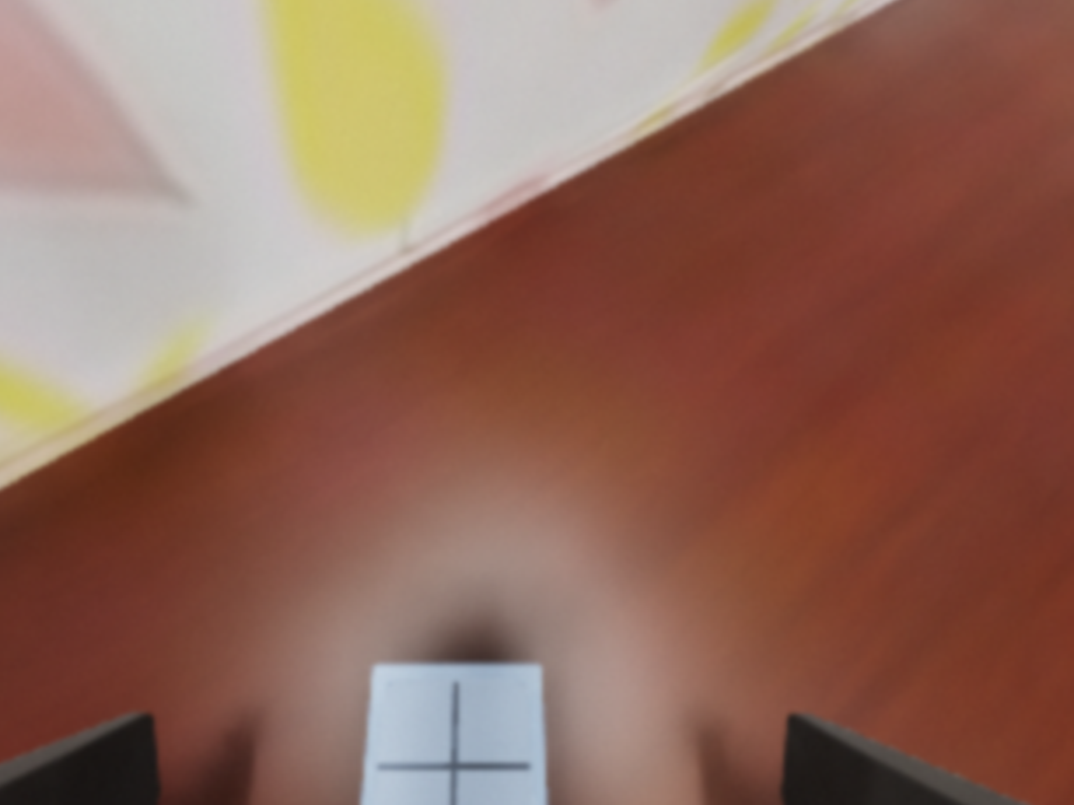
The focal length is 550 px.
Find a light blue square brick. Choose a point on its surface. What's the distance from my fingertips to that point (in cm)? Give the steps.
Where the fingertips would meet: pixel (470, 753), depth ≈ 7.8 cm
Light blue square brick: pixel (456, 743), depth ≈ 9.4 cm
Ahead = object depth - fingertip depth = 9.4 - 7.8 = 1.6 cm
Right of the fingertips ≈ -0.3 cm
Down from the fingertips ≈ 0.8 cm
Distance = √(ahead² + right² + down²) = √(1.6² + (-0.3)² + 0.8²) = 1.8 cm
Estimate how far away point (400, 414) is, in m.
0.149
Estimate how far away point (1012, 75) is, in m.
0.224
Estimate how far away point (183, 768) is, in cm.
11.2
